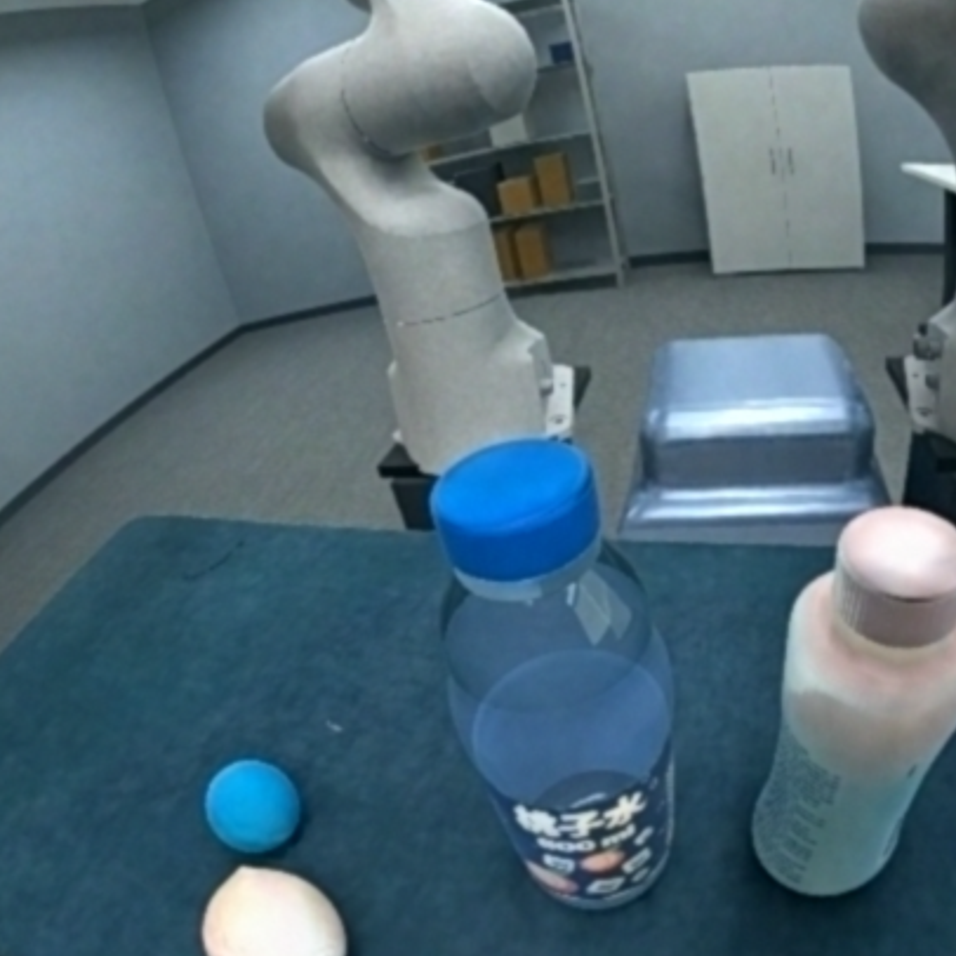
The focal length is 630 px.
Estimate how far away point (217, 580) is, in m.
0.516
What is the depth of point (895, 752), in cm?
14.3
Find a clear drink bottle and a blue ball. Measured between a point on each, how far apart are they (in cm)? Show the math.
Clear drink bottle: at (552, 641), depth ≈ 14.6 cm
Blue ball: at (241, 808), depth ≈ 26.7 cm
Gap across the image ≈ 18.5 cm
Depth gap = 26.7 - 14.6 = 12.1 cm
Distance = sqrt(gap across the image^2 + depth gap^2) = sqrt(18.5^2 + 12.1^2) = 22.1 cm
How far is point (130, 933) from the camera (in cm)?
24.4
